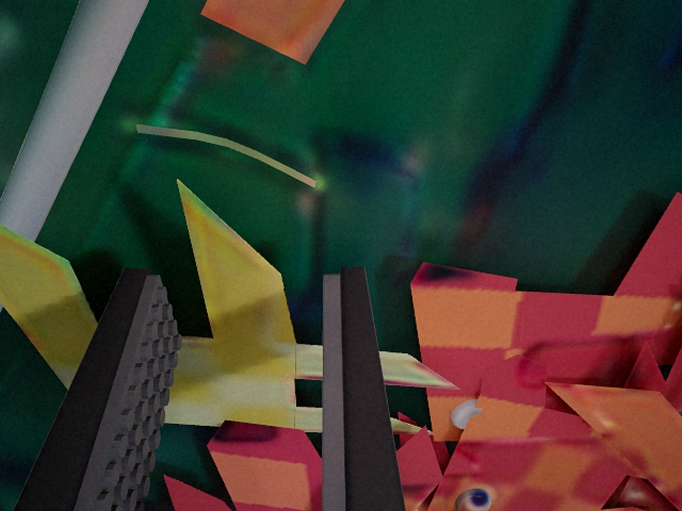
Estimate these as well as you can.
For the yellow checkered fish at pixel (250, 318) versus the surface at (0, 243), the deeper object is the yellow checkered fish at pixel (250, 318).
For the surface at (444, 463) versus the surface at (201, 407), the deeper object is the surface at (444, 463).
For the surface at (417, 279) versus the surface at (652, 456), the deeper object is the surface at (652, 456).
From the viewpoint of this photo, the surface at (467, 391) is 0.155 metres away.
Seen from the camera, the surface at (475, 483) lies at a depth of 0.172 metres.
